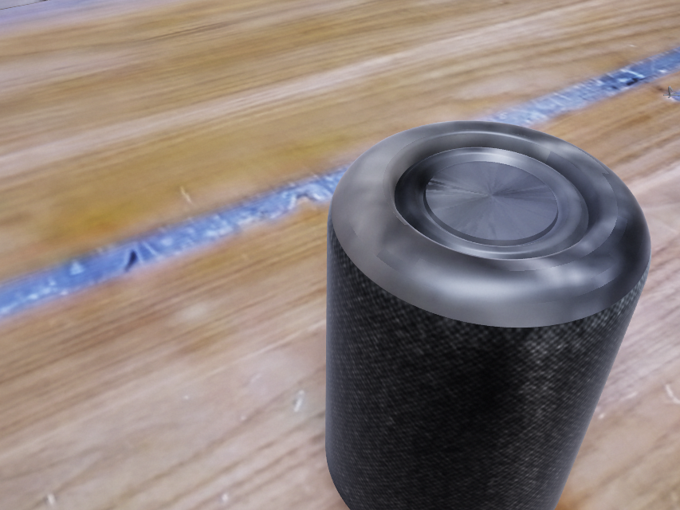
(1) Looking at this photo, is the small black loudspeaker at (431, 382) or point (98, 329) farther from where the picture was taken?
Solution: point (98, 329)
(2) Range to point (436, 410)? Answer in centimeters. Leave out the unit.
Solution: 17.3
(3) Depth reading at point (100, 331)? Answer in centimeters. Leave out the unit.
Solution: 28.1
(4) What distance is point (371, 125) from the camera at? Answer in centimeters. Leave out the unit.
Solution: 39.5
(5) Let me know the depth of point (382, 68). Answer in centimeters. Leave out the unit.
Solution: 44.2
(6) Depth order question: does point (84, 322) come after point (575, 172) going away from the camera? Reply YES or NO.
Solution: YES
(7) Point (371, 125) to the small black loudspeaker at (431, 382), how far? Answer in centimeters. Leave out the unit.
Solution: 24.7
